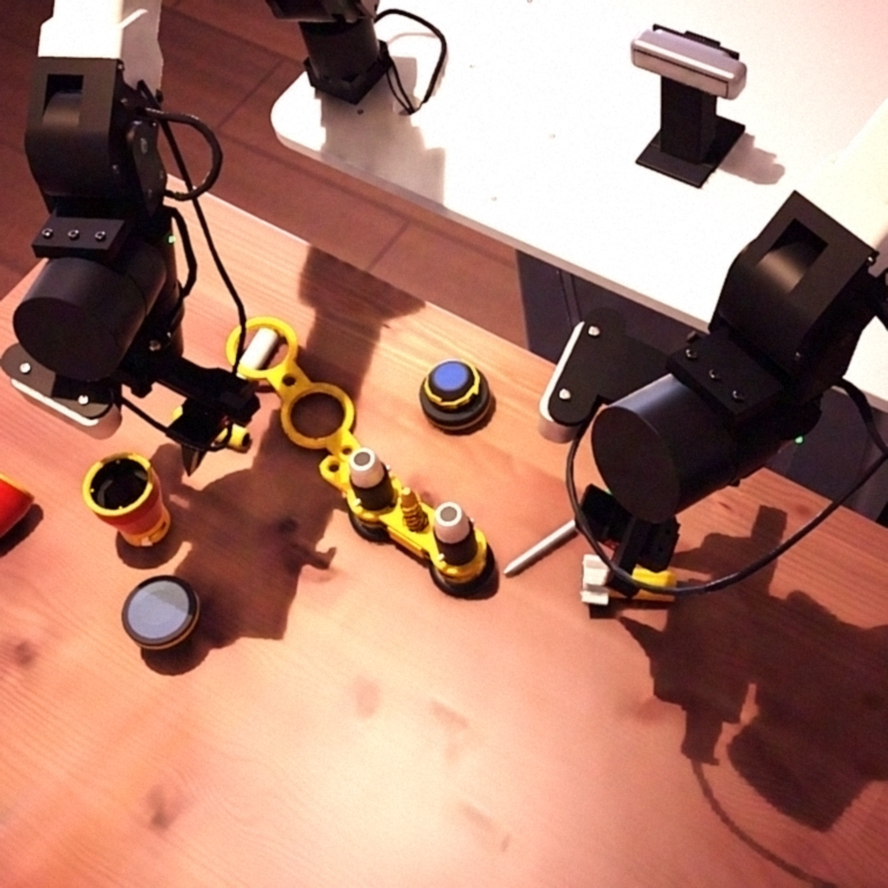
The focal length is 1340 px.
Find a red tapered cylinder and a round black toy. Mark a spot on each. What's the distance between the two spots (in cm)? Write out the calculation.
Red tapered cylinder: at (125, 476), depth ≈ 94.9 cm
Round black toy: at (175, 618), depth ≈ 89.4 cm
Gap in the image plane ≈ 10.4 cm
Depth gap = 94.9 - 89.4 = 5.5 cm
Distance = √(gap in the image plane² + depth gap²) = √(10.4² + 5.5²) = 11.8 cm
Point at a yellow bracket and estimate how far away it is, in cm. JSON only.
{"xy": [467, 549], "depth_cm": 88.0}
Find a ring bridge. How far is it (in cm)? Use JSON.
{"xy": [288, 370], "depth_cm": 101.6}
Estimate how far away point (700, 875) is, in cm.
79.9
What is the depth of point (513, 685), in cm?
87.7
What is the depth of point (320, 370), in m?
1.032
